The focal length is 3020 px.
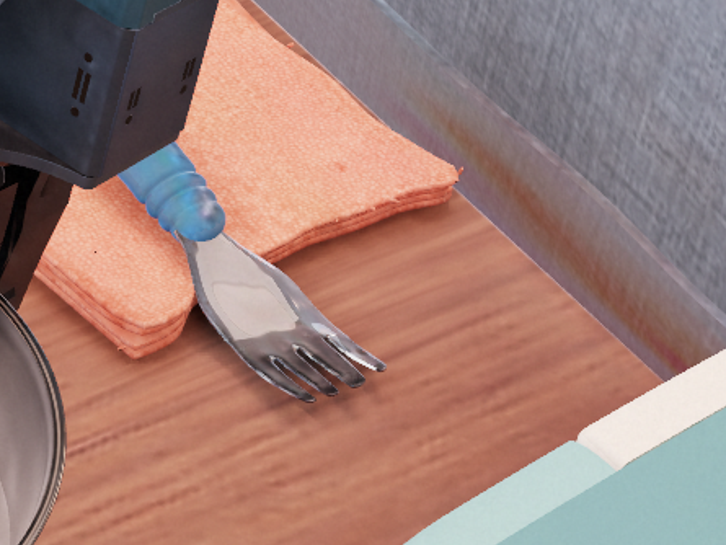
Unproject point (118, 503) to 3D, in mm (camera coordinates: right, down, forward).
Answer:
(-54, 51, 672)

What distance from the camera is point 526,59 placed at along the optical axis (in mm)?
911

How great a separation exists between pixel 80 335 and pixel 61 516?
0.190 feet

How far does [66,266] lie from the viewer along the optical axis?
28.05 inches

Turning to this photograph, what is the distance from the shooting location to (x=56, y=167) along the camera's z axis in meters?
0.539

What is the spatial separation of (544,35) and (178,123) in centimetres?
35.8

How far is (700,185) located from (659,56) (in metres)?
0.038

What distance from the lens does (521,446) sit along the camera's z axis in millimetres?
704

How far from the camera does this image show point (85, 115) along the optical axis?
531mm

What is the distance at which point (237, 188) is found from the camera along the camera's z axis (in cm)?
74.3

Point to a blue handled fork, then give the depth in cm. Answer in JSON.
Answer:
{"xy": [274, 327], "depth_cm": 71.4}

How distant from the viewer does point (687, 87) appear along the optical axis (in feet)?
2.727

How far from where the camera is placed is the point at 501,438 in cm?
70.5

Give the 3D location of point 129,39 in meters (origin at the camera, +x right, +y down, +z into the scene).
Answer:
(-0.040, -0.040, 0.520)
